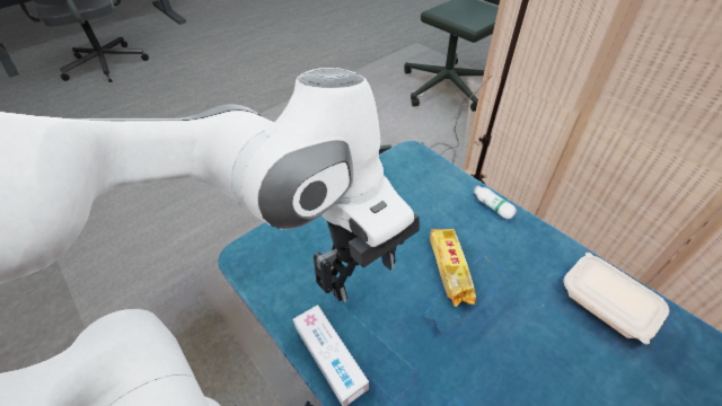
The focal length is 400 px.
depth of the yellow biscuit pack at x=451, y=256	36.5 inches.
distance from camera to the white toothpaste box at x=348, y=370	29.7 inches.
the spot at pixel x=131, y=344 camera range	16.6 inches.
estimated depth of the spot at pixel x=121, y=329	17.2 inches.
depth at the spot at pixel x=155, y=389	15.6 inches.
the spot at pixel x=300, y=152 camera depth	14.5 inches.
